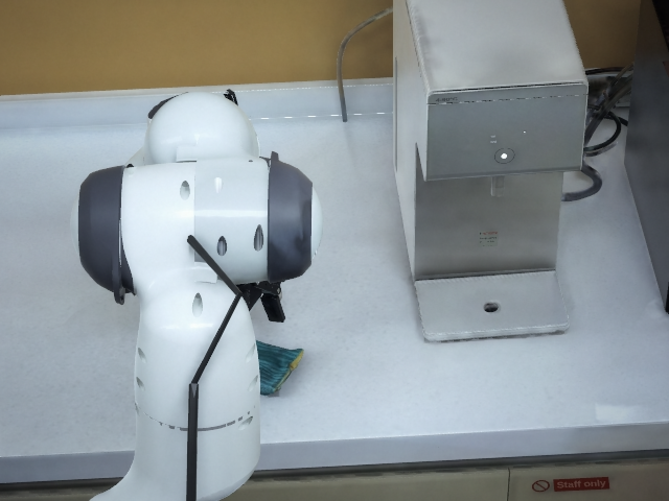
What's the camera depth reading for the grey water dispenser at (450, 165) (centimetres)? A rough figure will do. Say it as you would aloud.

Two hundred twenty-nine centimetres.

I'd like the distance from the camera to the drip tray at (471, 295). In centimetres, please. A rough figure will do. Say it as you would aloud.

Two hundred fifty centimetres.

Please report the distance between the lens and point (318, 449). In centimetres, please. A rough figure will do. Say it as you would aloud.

Two hundred thirty-seven centimetres.

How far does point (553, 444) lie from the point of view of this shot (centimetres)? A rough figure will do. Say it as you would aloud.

Two hundred thirty-nine centimetres.

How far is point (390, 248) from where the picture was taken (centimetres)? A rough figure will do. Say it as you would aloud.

Two hundred sixty centimetres.

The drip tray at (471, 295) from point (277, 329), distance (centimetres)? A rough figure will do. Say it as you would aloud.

Twenty-four centimetres.

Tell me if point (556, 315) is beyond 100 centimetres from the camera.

Yes.

